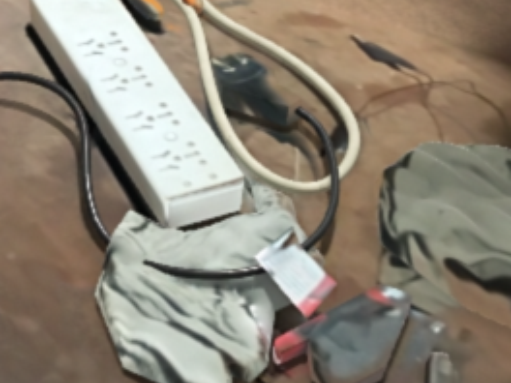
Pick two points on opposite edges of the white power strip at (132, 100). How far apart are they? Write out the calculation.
Physical span ≈ 6.6 cm
Edge pixels: (96, 124), (172, 74)
Span in the image = √((172 - 96)² + (124 - 74)²) = 91 px
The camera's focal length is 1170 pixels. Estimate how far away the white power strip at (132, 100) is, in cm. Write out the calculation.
Depth = focal length · physical span / span in the image = 1170 · 6.6 / 91 = 84.9 cm
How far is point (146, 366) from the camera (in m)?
0.707
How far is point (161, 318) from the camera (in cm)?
73.0
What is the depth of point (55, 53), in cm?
89.1
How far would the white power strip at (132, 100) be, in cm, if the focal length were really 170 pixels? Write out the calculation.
Depth = focal length · physical span / span in the image = 170 · 6.6 / 91 = 12.3 cm
